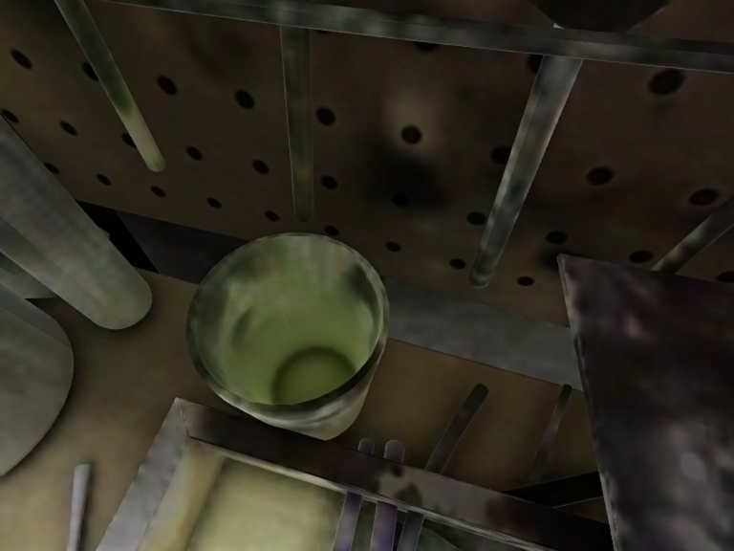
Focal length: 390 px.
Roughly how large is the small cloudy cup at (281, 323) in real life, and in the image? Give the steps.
Physical span ≈ 3.9 cm
Opposite edges: (195, 291), (379, 361)
Apparent span = √((379 - 195)² + (361 - 291)²) = 197 px
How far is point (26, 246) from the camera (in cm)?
9.0
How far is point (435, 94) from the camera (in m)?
0.098
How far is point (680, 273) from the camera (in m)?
0.121
